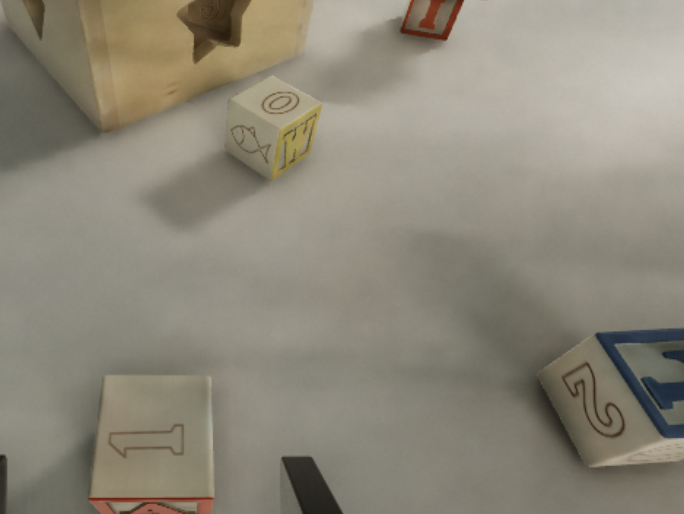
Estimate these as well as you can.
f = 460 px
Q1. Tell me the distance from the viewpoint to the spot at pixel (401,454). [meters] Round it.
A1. 0.16 m

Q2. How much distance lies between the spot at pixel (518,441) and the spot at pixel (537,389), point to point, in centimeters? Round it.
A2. 2 cm

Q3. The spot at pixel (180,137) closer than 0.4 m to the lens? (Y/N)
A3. Y

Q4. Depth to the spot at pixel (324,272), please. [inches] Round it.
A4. 8 in

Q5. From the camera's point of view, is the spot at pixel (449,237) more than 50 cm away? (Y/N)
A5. N

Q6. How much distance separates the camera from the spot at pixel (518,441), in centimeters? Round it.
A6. 17 cm

